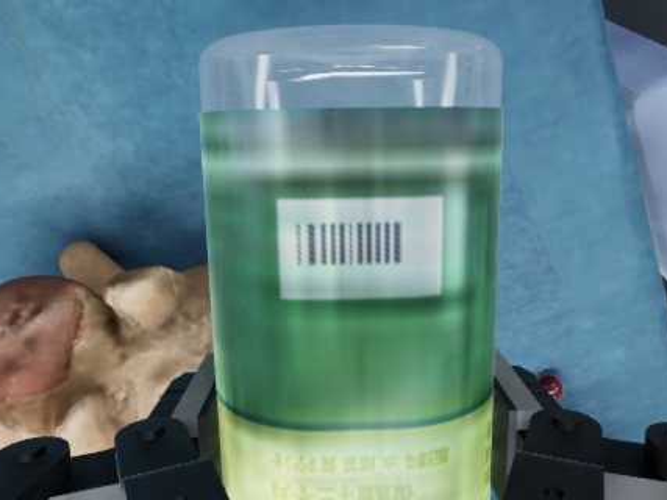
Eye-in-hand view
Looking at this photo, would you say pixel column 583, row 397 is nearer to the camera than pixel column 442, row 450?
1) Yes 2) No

2

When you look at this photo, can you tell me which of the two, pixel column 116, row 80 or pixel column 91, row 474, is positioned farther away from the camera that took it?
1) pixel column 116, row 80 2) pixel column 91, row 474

1

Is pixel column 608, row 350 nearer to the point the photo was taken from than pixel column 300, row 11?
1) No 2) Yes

1

